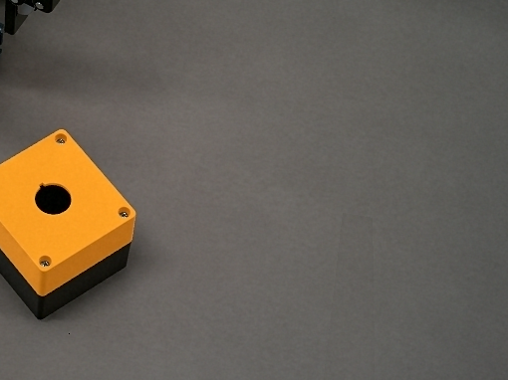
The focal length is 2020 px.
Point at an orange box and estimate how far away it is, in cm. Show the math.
Location: (59, 200)
Endpoints: (3, 162), (100, 283)
Span in pixels = sqrt((100 - 3)^2 + (283 - 162)^2) = 155 px
Physical span: about 10.1 cm
Distance = focal length * physical span / span in pixels = 2020 * 10.1 / 155 = 131.6 cm
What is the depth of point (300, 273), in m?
1.30
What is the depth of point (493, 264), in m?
1.32
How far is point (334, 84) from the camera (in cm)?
138.6
